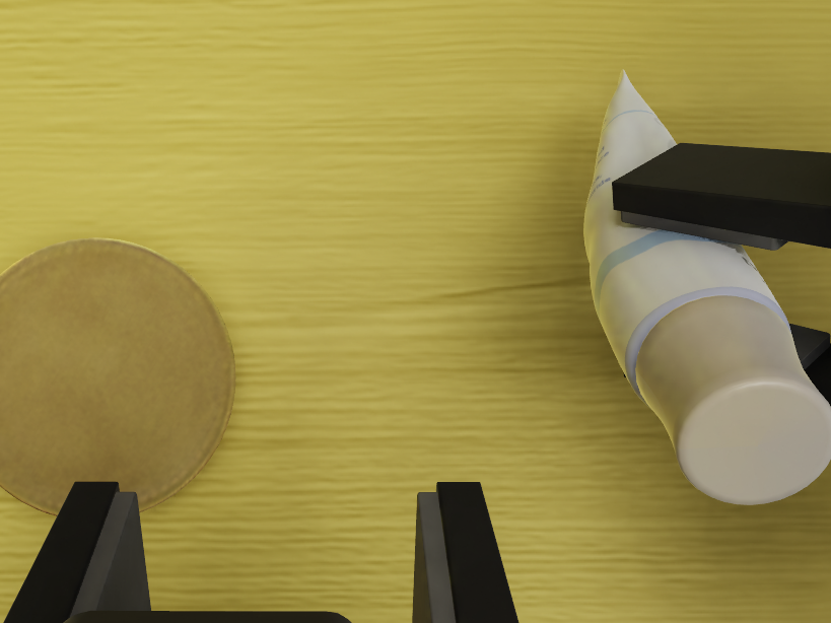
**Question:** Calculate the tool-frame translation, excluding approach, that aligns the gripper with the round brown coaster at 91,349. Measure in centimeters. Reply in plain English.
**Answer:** In the tool frame, pointing the fingers straight at the round brown coaster at 91,349 calls for a shift of 8.1 cm left and 5.8 cm down.

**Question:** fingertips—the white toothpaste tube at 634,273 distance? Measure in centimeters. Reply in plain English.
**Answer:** Right now, the white toothpaste tube at 634,273 is 9.5 cm from the gripper tips.

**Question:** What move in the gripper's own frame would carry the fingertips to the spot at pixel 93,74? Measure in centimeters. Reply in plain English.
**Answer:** To touch the spot at pixel 93,74, the robot must shift its gripper 8.2 cm left, 2.9 cm up and 22.4 cm forward.

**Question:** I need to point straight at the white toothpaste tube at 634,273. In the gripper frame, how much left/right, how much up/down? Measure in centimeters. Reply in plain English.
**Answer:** The in-plane displacement from the gripper axis to the white toothpaste tube at 634,273 amounts to 7.0 cm right and 2.2 cm up.

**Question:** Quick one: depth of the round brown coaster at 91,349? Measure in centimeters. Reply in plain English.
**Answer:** The distance from the camera to the round brown coaster at 91,349 is 32.8 cm.

